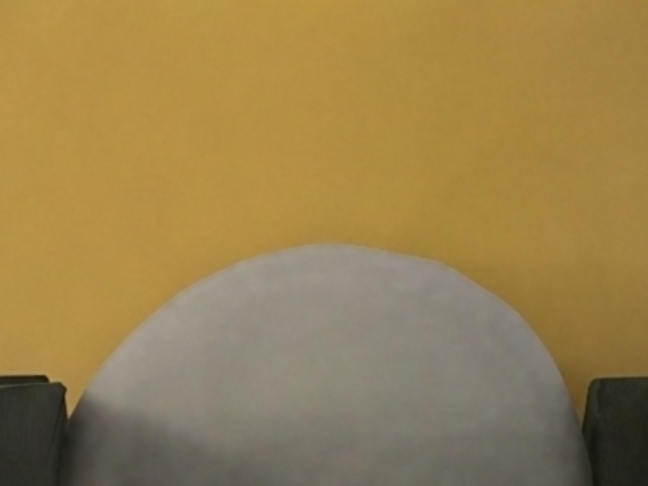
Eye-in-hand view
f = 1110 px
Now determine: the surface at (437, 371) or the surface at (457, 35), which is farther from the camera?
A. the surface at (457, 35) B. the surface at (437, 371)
A.

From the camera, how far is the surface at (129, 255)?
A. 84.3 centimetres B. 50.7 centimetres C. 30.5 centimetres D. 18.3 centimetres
D.

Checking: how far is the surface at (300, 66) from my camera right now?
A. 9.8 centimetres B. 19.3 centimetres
B.

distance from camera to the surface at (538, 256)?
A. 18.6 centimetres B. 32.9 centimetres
A.

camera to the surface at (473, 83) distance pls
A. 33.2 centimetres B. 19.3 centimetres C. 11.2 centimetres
B.

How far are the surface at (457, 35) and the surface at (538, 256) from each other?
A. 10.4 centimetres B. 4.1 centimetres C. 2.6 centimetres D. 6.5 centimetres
B.

